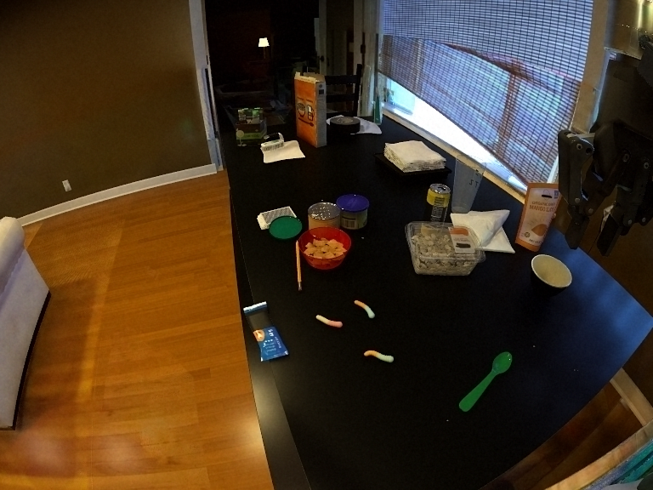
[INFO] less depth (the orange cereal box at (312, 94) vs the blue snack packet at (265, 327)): blue snack packet
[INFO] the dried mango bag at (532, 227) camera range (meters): 0.749
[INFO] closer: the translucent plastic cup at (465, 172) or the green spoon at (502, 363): green spoon
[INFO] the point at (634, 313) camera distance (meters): 0.558
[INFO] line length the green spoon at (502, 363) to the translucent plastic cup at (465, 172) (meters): 0.529
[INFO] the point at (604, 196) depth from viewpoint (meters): 0.194
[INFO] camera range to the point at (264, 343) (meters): 0.552
